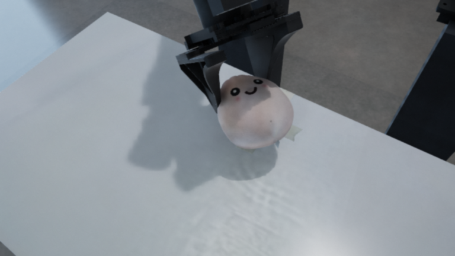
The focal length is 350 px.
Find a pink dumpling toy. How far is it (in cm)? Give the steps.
Position in the image: (250, 123)
Endpoints: (217, 111), (293, 111)
Apparent size = 293 - 217 = 76 px
Real size: about 8.9 cm
Depth = focal length * real size / apparent size = 350 * 8.9 / 76 = 41.0 cm
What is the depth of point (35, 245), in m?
0.413
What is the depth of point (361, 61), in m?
1.582
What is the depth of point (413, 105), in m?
0.740
